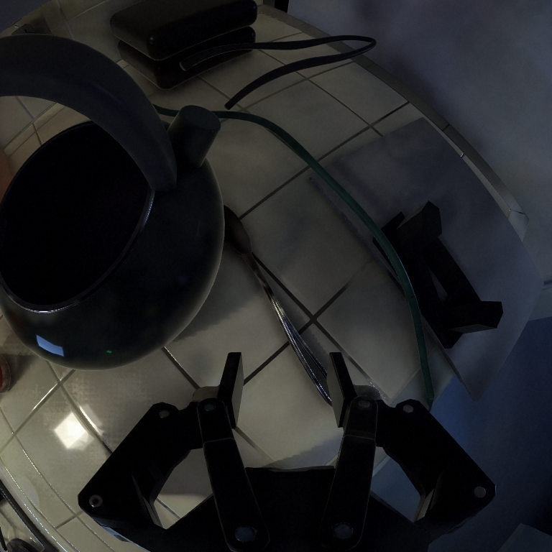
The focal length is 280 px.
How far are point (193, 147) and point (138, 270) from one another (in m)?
0.076

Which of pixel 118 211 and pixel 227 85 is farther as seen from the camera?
pixel 227 85

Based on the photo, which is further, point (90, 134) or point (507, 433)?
point (507, 433)

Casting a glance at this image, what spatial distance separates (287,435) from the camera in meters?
0.207

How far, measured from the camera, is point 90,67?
0.195 ft

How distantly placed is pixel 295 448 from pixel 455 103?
470mm

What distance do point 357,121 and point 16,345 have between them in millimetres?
468

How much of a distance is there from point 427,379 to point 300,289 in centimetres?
14.6

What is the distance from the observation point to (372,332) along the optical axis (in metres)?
0.235

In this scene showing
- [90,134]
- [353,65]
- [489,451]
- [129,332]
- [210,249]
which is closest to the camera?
[129,332]

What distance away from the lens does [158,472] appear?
8.3cm

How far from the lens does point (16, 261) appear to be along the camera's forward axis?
174 mm

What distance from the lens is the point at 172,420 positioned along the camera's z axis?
9.3 cm

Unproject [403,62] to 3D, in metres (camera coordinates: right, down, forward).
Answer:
(0.191, -0.320, 0.296)

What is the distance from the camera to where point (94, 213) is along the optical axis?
8.99 inches

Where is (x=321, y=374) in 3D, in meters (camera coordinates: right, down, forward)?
(0.039, 0.084, 0.223)

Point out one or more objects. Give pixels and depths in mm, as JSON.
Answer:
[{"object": "black stand", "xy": [422, 226], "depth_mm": 191}, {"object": "kitchen utensils", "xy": [235, 243], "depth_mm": 231}, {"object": "dark kettle", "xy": [139, 196], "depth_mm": 237}, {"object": "cord", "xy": [312, 163], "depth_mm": 221}]

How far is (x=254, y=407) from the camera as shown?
211 millimetres
